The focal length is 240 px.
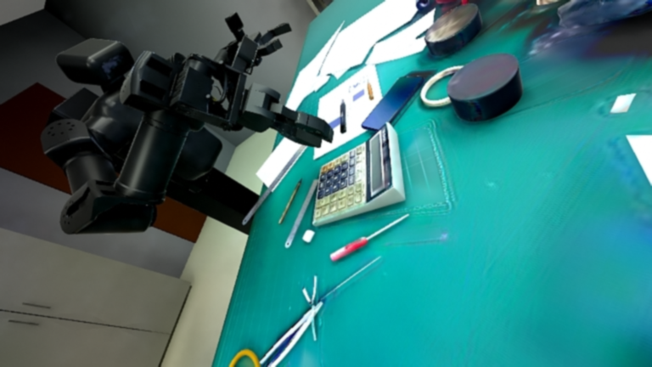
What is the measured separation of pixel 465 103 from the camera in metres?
0.35

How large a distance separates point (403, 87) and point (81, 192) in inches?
25.59

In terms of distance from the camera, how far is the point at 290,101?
1006 millimetres

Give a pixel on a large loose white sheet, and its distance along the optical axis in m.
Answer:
(296,98), 0.976 m

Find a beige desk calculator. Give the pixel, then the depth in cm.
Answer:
[342,196], 44.7 cm

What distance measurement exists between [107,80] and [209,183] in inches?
19.76

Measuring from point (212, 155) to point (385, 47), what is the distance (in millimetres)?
711

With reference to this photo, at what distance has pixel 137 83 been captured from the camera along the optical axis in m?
0.35

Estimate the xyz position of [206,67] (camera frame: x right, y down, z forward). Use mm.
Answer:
(-195, -190, 386)

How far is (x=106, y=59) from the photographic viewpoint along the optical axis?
63.0cm

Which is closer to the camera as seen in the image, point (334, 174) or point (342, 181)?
point (342, 181)

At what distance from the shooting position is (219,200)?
1062mm

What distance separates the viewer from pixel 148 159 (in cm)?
41.9

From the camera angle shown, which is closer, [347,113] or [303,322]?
[303,322]

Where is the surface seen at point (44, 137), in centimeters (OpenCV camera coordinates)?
(-65.9, -10.8, 55.2)

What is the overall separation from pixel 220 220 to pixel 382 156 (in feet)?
3.40

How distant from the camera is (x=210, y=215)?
1.16 m

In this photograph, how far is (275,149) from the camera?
2.736 ft

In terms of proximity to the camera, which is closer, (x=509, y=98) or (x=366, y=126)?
(x=509, y=98)
